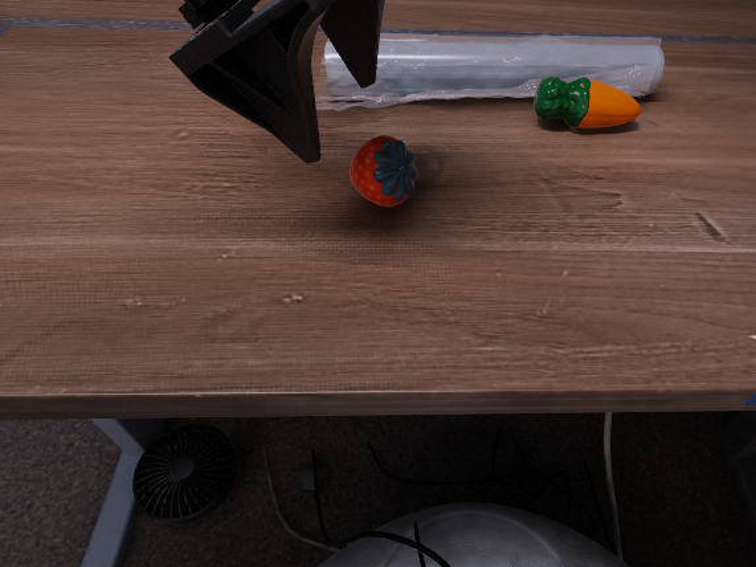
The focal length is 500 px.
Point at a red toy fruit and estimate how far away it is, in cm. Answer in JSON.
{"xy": [395, 175], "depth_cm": 33.1}
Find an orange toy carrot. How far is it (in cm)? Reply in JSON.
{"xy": [591, 109], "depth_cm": 41.2}
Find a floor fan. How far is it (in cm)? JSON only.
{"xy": [175, 496], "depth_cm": 105.5}
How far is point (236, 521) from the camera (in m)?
1.080
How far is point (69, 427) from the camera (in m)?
1.201
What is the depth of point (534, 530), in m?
0.689
